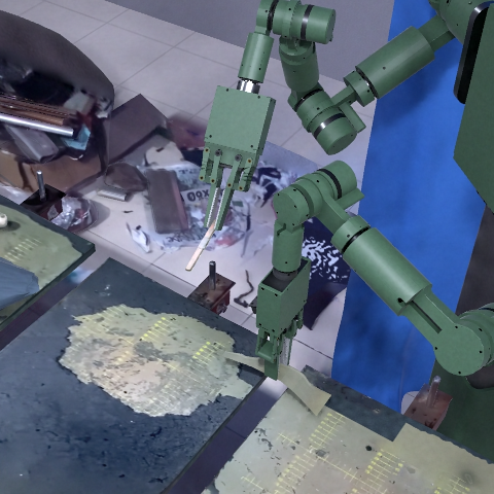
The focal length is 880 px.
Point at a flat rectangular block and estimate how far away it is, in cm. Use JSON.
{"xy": [170, 205], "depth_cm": 332.6}
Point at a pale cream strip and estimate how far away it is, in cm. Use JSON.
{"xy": [300, 388], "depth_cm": 147.3}
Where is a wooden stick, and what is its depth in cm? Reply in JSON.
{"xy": [190, 263], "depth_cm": 141.2}
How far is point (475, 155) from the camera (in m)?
1.43
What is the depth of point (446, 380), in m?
1.70
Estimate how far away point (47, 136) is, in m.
3.29
